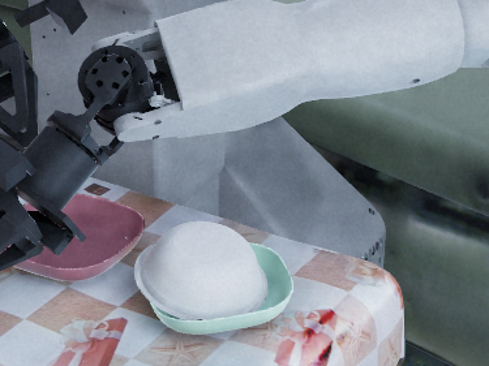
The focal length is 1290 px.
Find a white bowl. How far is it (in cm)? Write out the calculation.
Position in the image: (193, 283)
Edge pixels: (134, 270), (261, 270)
Size in the image = 261 - 134 = 127 px
Actual size ≈ 12.7 cm
Distance from the camera = focal length · actual size / size in the image = 1290 · 12.7 / 127 = 129.0 cm
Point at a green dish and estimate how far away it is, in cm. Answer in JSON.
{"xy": [274, 278], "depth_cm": 133.5}
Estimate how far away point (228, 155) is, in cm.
180.1
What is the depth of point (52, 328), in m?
1.257
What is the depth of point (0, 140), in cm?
102.4
